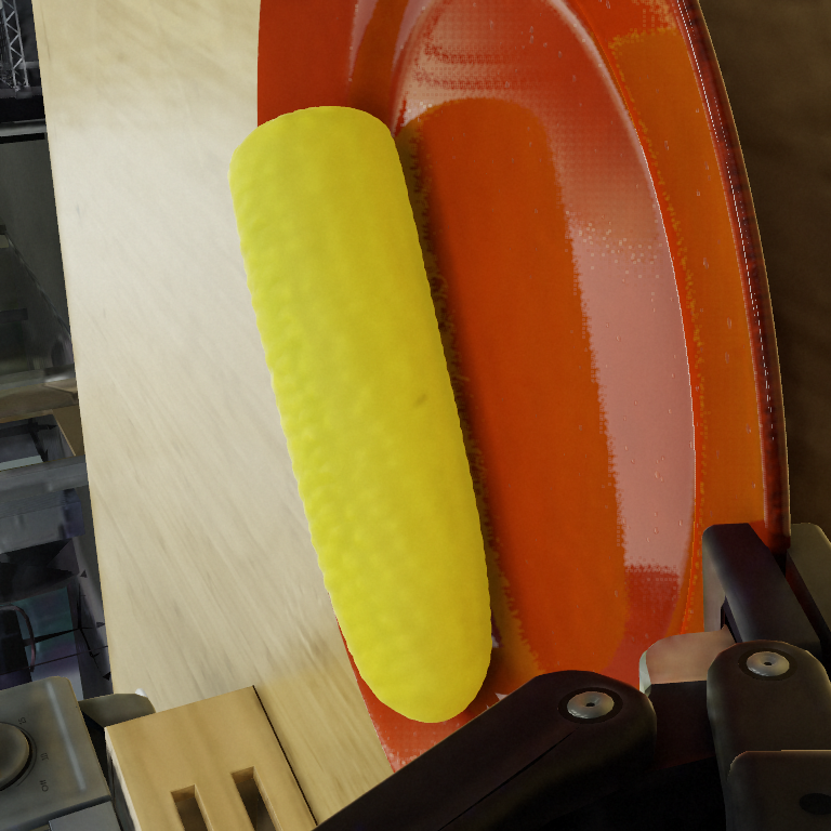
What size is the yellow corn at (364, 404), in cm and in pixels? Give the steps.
True size ≈ 14.5 cm
Edge pixels: (298, 110), (437, 722)
Size in the image = √((437 − 298)² + (722 − 110)²) = 628 px
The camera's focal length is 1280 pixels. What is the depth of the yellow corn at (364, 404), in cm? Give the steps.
Depth = focal length × true size / size in the image = 1280 × 14.5 / 628 = 29.6 cm
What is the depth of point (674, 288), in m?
0.211
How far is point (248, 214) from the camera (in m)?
0.302
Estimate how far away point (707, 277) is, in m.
0.171
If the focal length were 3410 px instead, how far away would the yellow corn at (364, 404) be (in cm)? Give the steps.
Depth = focal length × true size / size in the image = 3410 × 14.5 / 628 = 78.7 cm
